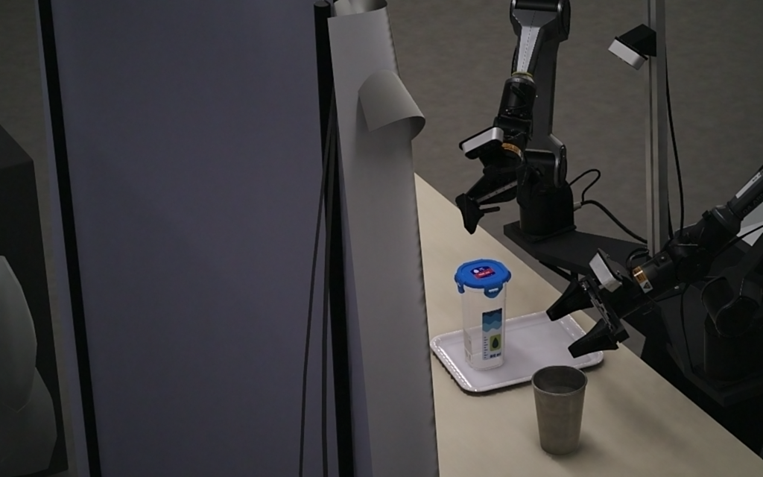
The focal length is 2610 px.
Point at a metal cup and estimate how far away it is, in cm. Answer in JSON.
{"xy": [565, 398], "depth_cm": 407.9}
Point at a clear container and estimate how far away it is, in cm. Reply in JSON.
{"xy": [475, 311], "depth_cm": 431.1}
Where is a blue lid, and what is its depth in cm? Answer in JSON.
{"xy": [475, 276], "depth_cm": 430.5}
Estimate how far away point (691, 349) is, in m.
4.32
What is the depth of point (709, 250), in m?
4.10
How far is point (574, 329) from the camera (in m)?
4.46
